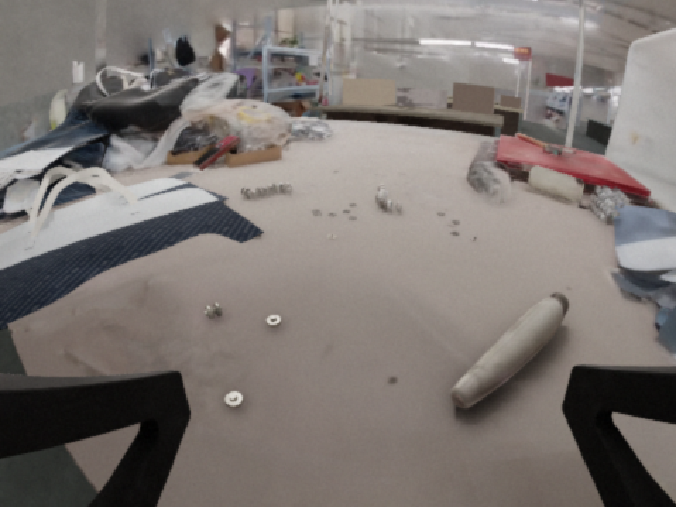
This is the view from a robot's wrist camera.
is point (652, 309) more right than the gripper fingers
yep
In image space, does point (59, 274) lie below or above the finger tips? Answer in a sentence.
Point (59, 274) appears above the finger tips in the 2D image.
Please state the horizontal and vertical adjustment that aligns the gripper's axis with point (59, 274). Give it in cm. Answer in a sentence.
The in-plane displacement from the gripper axis to point (59, 274) amounts to 38.5 cm to the left and 3.1 cm down.
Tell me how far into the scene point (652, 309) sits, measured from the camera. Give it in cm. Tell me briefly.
25.7 cm.
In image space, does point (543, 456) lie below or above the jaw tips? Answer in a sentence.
Point (543, 456) appears below the jaw tips in the photo.
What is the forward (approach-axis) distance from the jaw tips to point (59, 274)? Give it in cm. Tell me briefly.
Estimated 21.6 cm.
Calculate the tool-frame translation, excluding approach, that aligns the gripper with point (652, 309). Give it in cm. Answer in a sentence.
The gripper should go 32.2 cm to the right and 6.2 cm down.
